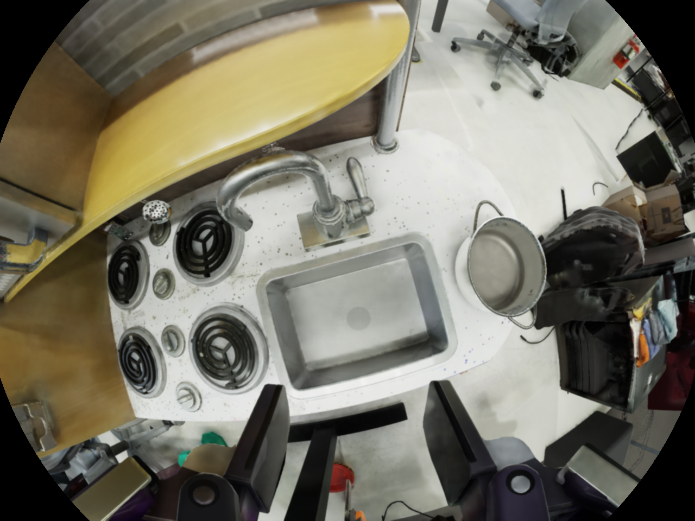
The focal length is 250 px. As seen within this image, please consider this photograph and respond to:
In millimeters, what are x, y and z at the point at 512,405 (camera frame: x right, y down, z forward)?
(710, 621, 797)

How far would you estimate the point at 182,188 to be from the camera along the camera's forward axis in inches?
13.71

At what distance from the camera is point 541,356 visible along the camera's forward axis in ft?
2.703

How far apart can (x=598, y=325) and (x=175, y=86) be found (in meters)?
1.343

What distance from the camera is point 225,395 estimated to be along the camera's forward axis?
31.4cm

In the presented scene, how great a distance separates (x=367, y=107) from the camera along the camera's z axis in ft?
0.990

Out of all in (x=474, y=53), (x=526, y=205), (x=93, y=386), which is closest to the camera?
(x=93, y=386)

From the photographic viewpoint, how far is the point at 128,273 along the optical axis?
0.334 meters

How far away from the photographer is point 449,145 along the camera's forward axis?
1.196ft

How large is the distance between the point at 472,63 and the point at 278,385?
178.6cm

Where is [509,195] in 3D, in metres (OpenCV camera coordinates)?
(0.717, -0.288, 0.938)

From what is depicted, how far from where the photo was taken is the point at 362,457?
79.1 centimetres

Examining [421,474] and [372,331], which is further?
[421,474]

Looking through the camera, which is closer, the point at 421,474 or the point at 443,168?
the point at 443,168

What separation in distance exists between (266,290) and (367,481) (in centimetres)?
100.3

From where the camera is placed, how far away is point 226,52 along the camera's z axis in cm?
11.8

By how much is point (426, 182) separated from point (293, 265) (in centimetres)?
22.9
